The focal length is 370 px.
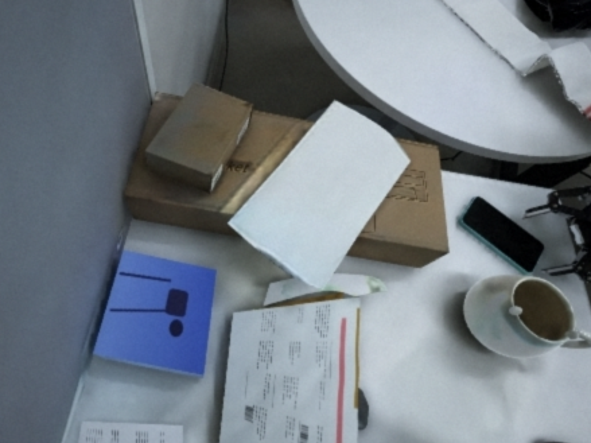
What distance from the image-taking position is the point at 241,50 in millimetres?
1711

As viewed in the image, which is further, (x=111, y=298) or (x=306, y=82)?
(x=306, y=82)

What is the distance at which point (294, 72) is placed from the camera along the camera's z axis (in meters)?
1.73

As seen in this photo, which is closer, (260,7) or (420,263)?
(420,263)

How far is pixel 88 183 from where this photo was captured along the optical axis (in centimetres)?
35.2

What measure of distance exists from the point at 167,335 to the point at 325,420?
21.0 cm

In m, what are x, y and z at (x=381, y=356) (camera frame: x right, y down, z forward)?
(0.118, 0.188, 0.541)

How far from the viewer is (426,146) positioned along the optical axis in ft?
1.99

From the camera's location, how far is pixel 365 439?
0.49 m

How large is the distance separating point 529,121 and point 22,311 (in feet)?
2.96

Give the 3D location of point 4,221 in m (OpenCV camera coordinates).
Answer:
(-0.191, 0.000, 0.227)

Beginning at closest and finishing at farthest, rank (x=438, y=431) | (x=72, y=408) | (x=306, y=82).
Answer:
(x=72, y=408) < (x=438, y=431) < (x=306, y=82)

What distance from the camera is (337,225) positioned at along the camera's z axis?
49.9 centimetres

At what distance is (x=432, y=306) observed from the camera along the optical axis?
1.934 ft

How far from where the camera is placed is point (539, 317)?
58.0 centimetres

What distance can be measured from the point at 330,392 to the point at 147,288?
0.26m

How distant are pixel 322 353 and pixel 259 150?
290mm
